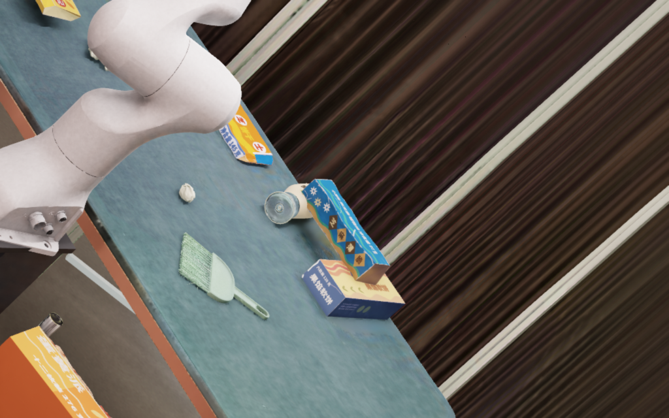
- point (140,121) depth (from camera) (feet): 11.4
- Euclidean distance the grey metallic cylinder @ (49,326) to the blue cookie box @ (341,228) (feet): 2.2
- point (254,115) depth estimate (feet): 15.7
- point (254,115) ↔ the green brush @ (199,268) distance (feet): 3.1
